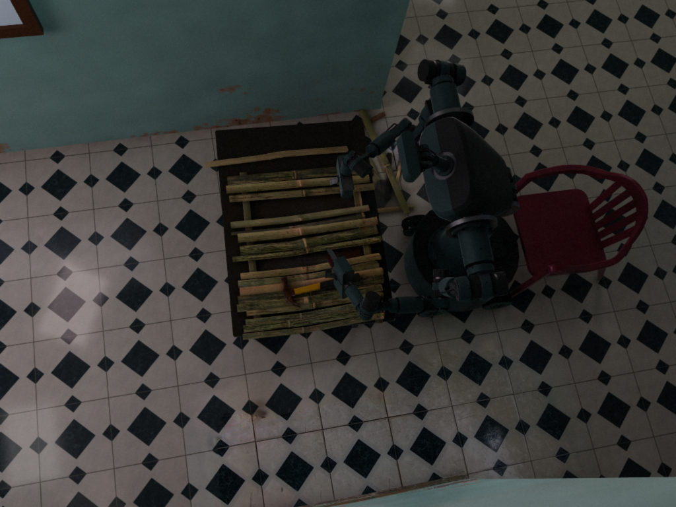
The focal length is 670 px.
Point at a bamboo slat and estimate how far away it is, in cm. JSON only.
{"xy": [218, 162], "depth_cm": 278.7}
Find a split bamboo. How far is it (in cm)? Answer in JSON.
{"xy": [251, 303], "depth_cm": 259.4}
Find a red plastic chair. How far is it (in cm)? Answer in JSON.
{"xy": [569, 245], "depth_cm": 307.4}
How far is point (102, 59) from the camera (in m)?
2.730
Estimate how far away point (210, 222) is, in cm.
324.2
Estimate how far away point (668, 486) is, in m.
1.277
